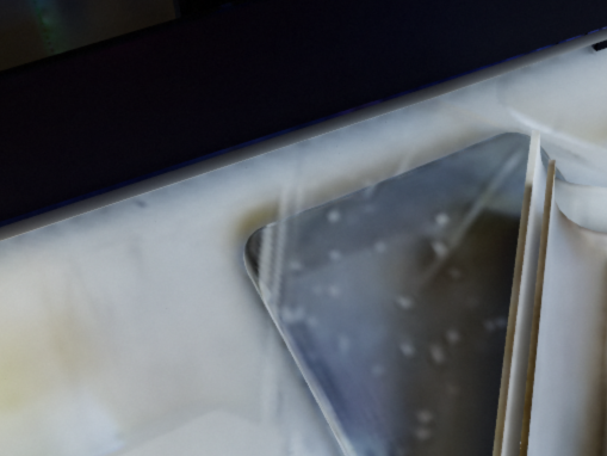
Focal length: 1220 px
<question>what depth is point (383, 302) at</question>
<answer>I'd estimate 27.1 cm.</answer>
<question>Point (484, 4) — depth?</question>
<answer>About 28.5 cm.</answer>
<question>What depth does the camera see point (174, 129) at?</question>
<answer>Maybe 27.8 cm.</answer>
<question>depth from camera for point (76, 0)</question>
<answer>Its depth is about 33.8 cm.</answer>
<question>how far is it point (465, 186) to point (78, 162)</question>
<answer>Close to 9.0 cm.</answer>
<question>What's the range from the camera to point (37, 184)?</question>
<answer>Its depth is about 27.5 cm.</answer>
<question>Range to point (465, 186)?</question>
<answer>Looks like 28.9 cm.</answer>
